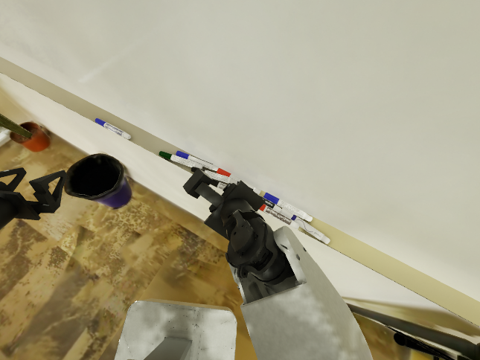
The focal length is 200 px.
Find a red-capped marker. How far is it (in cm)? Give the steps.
Location: (287, 222)
Edges: (265, 208), (299, 227)
Apparent size = √((299 − 265)² + (227 − 208)²) = 39 px
Actual size ≈ 9.7 cm
Distance from the camera = focal length × actual size ÷ apparent size = 200 × 9.7 ÷ 39 = 49.7 cm
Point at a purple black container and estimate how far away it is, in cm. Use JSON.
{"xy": [101, 183], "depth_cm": 137.4}
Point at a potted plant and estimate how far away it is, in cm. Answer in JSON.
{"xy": [24, 137], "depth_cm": 150.5}
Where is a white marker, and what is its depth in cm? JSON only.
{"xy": [303, 225], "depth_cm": 51.2}
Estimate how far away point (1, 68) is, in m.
0.772
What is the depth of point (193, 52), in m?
0.329
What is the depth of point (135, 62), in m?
0.420
